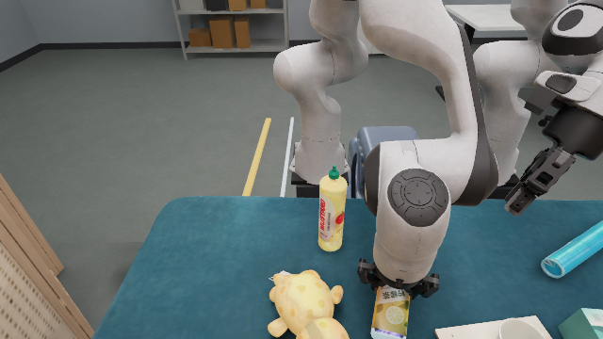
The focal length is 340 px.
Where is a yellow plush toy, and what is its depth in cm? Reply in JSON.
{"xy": [303, 295], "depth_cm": 61.6}
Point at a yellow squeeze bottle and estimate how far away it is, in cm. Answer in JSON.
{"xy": [336, 203], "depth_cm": 71.9}
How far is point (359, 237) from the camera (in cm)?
84.7
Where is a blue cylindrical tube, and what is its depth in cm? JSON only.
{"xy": [573, 255], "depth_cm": 74.1}
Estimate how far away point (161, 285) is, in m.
0.74
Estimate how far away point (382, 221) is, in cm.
42.4
